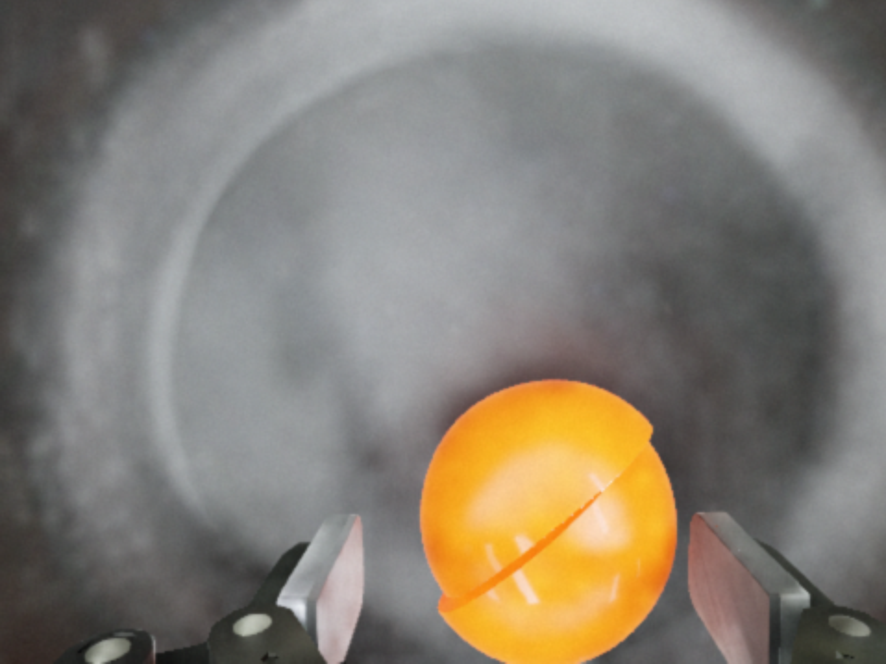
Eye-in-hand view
The lateral move that lines the hand up with pixel (759,8) is 2.2 inches to the right.
Reaching pixel (165,463) means the fingers travel 3.7 inches to the left, 0.4 inches up and 0.8 inches forward.
The axial distance from the jaws to pixel (430,337) is 0.8 inches.
To line the gripper up with pixel (430,337), it should move 0.9 inches to the left and 1.8 inches up.
In the gripper's camera frame, the direction toward pixel (759,8) is up.
For the fingertips to be even with pixel (759,8), the arm must advance 0.2 inches.
